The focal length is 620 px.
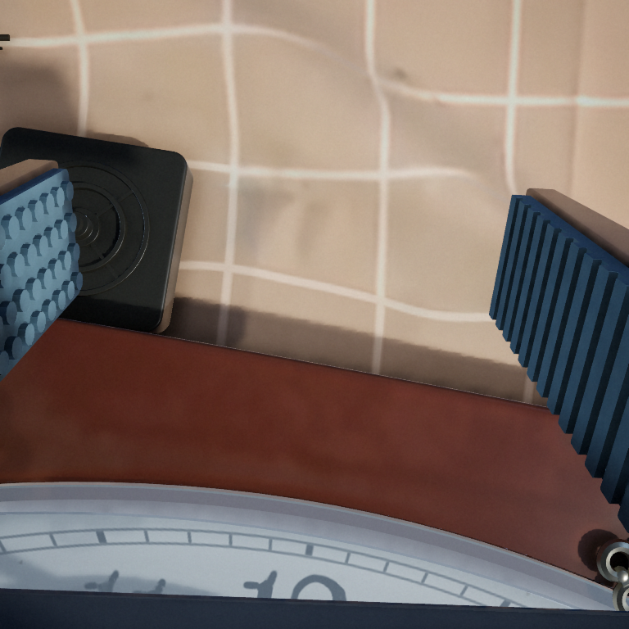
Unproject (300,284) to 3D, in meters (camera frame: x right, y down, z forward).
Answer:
(-0.004, -0.010, 0.203)

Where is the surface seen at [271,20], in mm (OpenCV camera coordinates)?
(-14, -94, 198)

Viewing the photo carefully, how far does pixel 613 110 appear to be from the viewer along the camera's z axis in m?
0.208

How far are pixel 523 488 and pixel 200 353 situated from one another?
9.5 centimetres

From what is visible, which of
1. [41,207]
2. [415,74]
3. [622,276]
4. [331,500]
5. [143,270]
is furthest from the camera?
[415,74]

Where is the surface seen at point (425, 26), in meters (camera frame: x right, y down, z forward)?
(0.038, -0.099, 0.211)

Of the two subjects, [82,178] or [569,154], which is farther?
[569,154]

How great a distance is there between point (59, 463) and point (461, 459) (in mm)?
107

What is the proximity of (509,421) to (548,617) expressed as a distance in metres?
0.152

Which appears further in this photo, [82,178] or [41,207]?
[82,178]

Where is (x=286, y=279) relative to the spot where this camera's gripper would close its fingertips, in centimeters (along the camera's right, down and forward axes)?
(-0.5, 0.4, 9.0)

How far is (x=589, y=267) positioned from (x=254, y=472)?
113mm

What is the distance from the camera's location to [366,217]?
20.1 centimetres

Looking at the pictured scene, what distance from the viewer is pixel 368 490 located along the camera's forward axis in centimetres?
16.5

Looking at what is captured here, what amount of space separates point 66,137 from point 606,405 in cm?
17.3

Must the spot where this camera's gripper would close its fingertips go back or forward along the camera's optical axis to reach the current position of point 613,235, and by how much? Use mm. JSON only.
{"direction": "back", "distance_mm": 34}

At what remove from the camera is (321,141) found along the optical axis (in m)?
0.197

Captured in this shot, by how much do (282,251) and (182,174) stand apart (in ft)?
0.131

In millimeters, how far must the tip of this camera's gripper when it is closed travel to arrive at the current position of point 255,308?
91

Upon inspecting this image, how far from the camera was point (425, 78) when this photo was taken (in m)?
0.209

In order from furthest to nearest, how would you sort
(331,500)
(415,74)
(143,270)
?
(415,74)
(143,270)
(331,500)

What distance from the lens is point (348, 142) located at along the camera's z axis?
0.195m

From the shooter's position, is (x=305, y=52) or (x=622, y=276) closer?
(x=622, y=276)

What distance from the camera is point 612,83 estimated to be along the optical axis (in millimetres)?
208

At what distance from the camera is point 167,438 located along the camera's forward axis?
0.163m

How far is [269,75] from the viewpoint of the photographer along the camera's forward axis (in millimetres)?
200

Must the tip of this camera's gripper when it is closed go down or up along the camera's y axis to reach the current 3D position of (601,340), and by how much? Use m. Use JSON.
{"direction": "down", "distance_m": 0.018}
